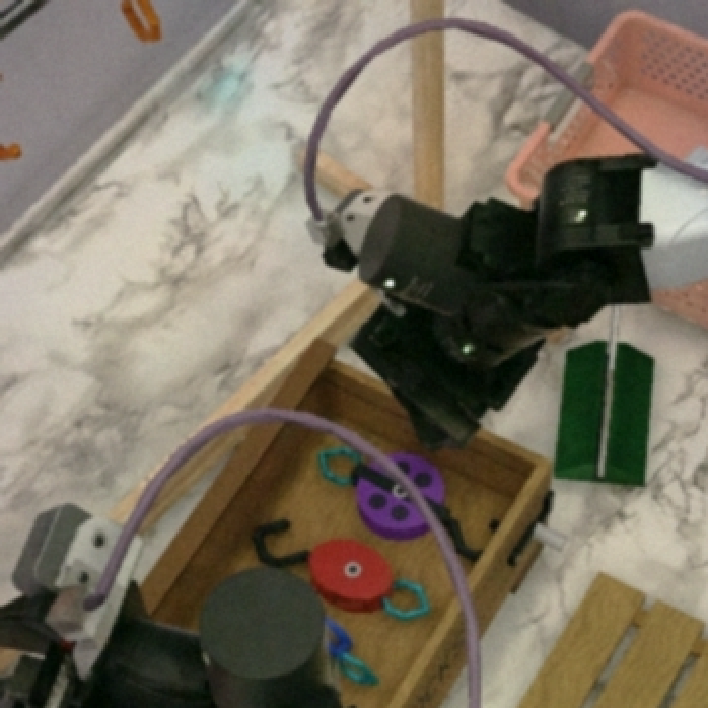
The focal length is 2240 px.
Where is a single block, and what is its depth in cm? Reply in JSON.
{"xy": [354, 575], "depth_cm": 153.4}
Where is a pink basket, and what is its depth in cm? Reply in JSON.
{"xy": [662, 122], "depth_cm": 184.7}
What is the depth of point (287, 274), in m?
1.758
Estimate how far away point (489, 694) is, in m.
1.569
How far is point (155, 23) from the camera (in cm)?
124.5
